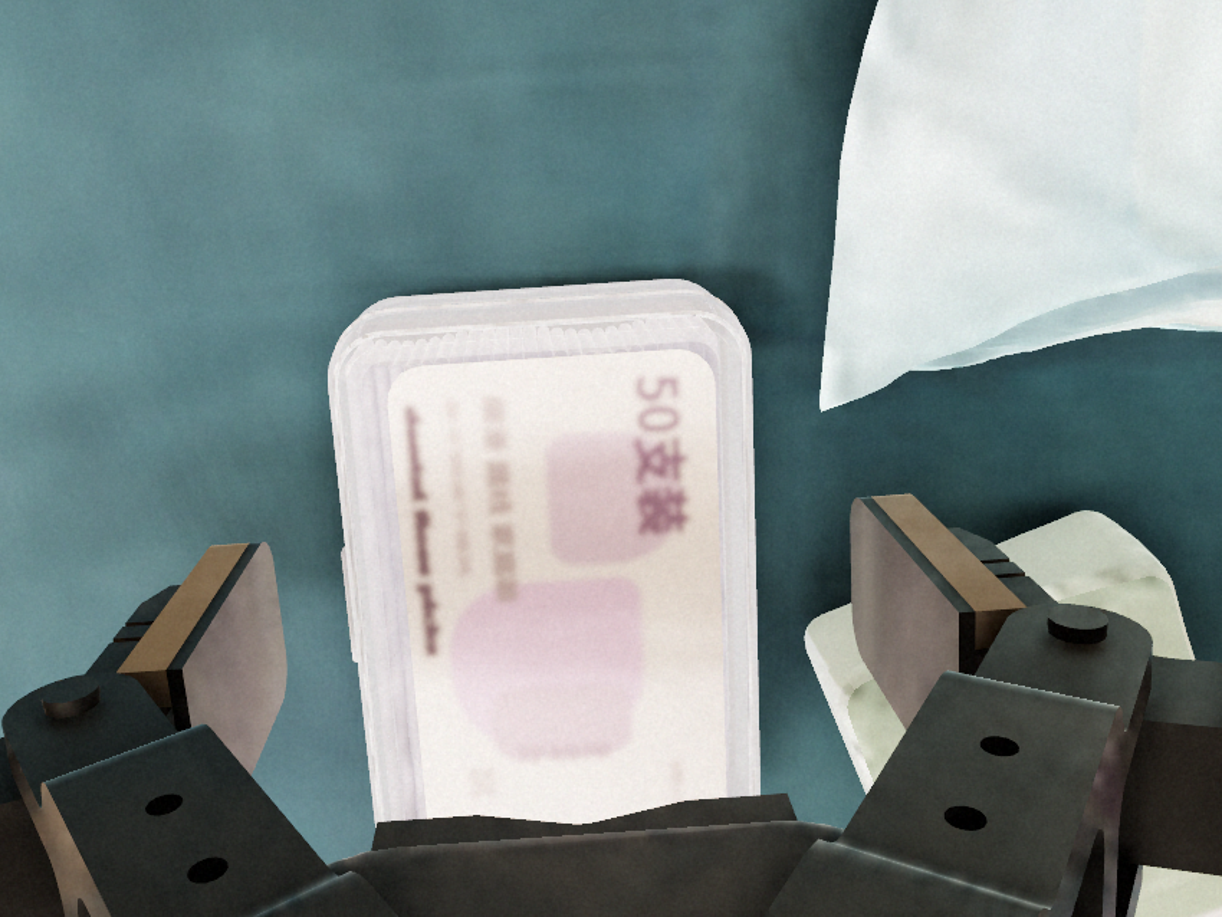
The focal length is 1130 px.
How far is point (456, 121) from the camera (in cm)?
16.7
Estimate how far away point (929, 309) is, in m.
0.14
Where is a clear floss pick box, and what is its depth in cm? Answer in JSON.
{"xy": [532, 423], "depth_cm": 15.1}
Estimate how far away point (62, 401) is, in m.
0.18
